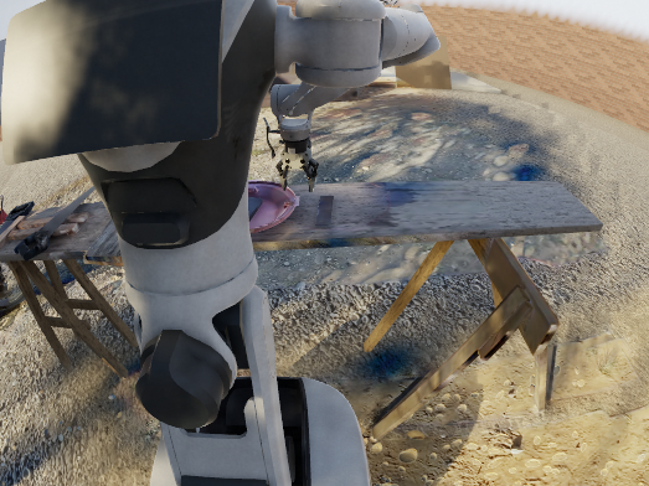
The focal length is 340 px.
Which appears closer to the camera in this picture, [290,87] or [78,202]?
[290,87]

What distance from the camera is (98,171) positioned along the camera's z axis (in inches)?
13.76

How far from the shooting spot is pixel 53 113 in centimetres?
24.8

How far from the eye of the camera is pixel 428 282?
1.817 metres

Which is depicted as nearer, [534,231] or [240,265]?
[240,265]

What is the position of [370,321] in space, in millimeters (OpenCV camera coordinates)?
(218, 380, 1618)

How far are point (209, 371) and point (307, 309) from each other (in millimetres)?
1272

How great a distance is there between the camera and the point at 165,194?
387mm

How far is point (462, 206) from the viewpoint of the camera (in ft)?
3.261

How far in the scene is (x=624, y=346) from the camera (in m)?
1.271

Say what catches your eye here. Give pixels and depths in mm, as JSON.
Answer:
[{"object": "black handled handsaw", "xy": [21, 208], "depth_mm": 1111}]

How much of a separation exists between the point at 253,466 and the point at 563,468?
1.178 metres

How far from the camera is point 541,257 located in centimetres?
192.1

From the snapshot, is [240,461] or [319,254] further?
[319,254]

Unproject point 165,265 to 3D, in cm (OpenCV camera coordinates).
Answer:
(-21.8, 3.2, 43.8)

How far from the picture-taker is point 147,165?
1.124ft

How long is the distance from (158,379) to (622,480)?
1.620 metres

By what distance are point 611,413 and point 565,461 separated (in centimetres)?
36.5
